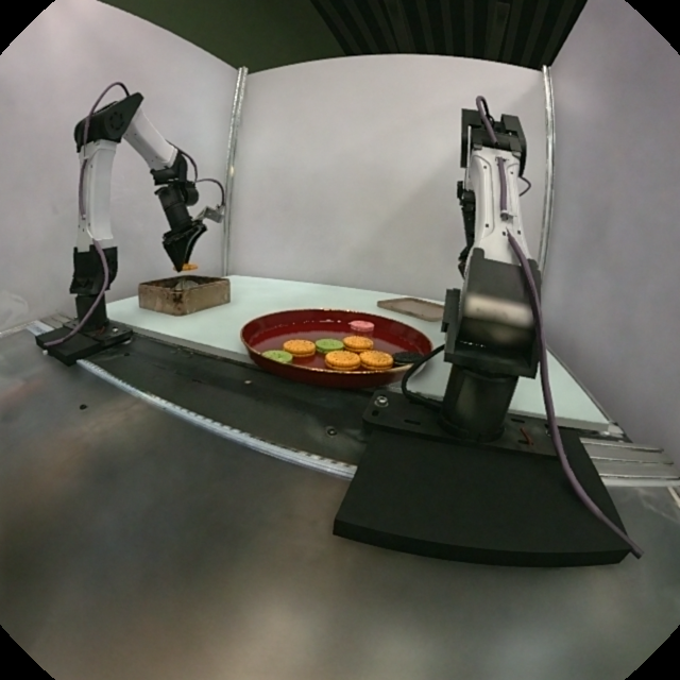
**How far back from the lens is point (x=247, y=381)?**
Point (x=247, y=381) has a depth from the camera of 35.4 centimetres.

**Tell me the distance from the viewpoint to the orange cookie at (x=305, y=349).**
The z-distance from the camera to the orange cookie at (x=305, y=349) is 43.3 centimetres.

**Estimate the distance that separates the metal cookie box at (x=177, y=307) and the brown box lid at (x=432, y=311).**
Measured point to point, the metal cookie box at (x=177, y=307) and the brown box lid at (x=432, y=311) are 64.8 centimetres apart.

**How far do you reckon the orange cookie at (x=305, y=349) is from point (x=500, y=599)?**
A string stretched from the orange cookie at (x=305, y=349) to point (x=500, y=599) would measure 37.6 centimetres.

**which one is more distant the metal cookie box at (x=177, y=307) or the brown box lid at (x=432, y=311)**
Between the metal cookie box at (x=177, y=307) and the brown box lid at (x=432, y=311), the one lying at greater depth is the brown box lid.

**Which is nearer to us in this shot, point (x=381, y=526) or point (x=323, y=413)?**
Between point (x=323, y=413) and point (x=381, y=526), the nearer to the camera turns out to be point (x=381, y=526).

